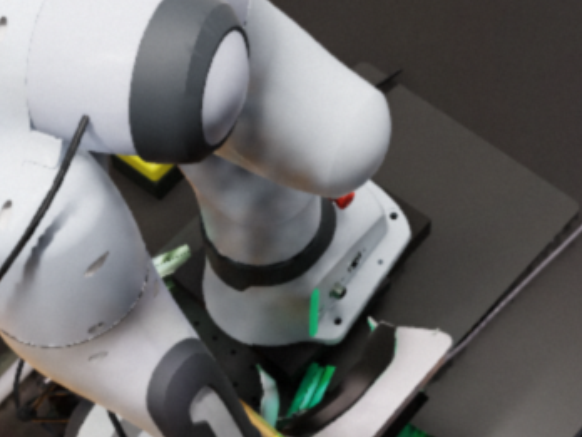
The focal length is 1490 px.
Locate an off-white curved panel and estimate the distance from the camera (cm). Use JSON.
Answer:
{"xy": [347, 411], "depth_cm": 127.7}

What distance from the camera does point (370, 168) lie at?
1.179 meters

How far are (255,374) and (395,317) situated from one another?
15.6 cm

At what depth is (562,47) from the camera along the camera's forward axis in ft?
5.635

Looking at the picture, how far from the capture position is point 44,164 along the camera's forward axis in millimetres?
885

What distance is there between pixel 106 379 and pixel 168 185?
0.666 metres

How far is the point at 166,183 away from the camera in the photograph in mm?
1620

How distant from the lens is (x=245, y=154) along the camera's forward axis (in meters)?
1.155

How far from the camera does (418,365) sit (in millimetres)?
1258

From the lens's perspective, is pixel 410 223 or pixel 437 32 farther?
pixel 437 32

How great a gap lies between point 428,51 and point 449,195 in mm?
206

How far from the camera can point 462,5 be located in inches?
69.16

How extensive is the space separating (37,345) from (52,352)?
0.036ft

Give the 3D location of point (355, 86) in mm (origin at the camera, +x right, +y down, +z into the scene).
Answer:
(50, -103, 1165)

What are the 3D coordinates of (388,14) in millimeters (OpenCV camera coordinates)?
(115, -239, 1755)

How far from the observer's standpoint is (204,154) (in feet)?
2.906
